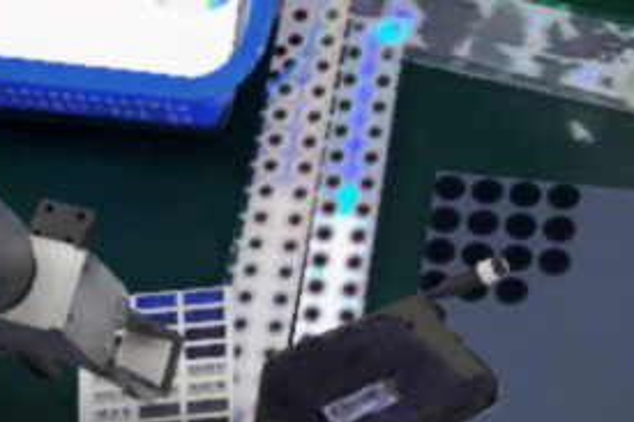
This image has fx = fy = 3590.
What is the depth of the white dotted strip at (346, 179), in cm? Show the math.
Real span ~ 3.7 cm
Endpoints: (320, 175), (387, 186)
Apparent span = sqrt((387 - 320)**2 + (186 - 175)**2) = 68 px
Depth = focal length * real span / apparent span = 3590 * 3.7 / 68 = 195.3 cm
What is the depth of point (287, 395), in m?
1.726
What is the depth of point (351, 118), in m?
1.954
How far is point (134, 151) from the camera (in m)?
1.955
